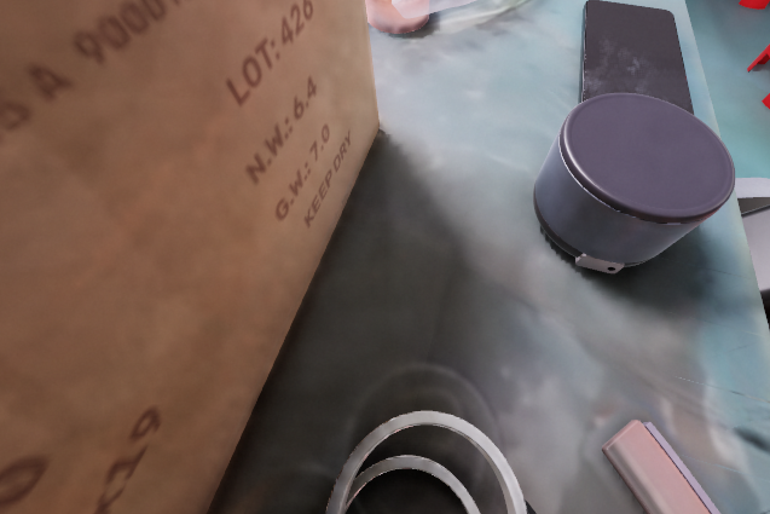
need to line up on the pink box cutter, how much each way
Answer: 9.6cm right and 2.0cm down.
Depth to the pink box cutter, please.
Answer: 12.3cm.
